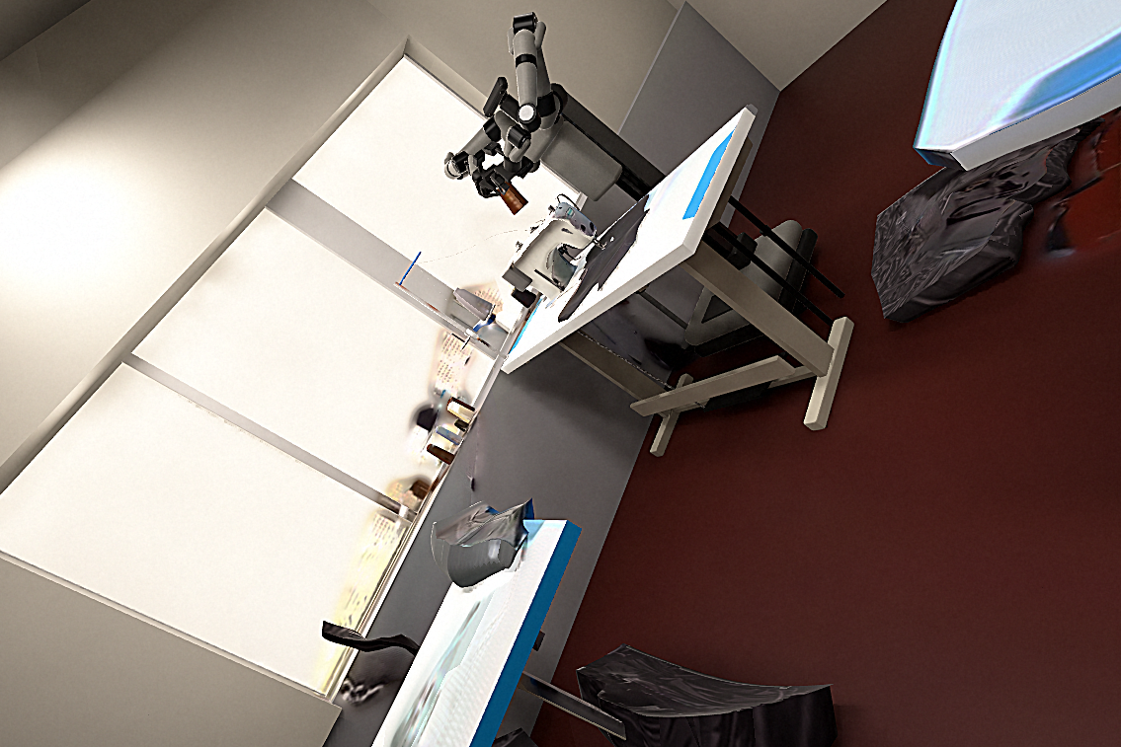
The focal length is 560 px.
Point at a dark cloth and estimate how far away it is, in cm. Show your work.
Location: (598, 263)
Edges: (558, 318), (648, 198)
Apparent size = sqrt((648 - 558)**2 + (318 - 198)**2) = 150 px
Actual size ~ 48.5 cm
Distance = focal length * actual size / apparent size = 560 * 48.5 / 150 = 181.1 cm
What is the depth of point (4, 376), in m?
1.69
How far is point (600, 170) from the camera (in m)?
2.09
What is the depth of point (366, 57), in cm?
253.6
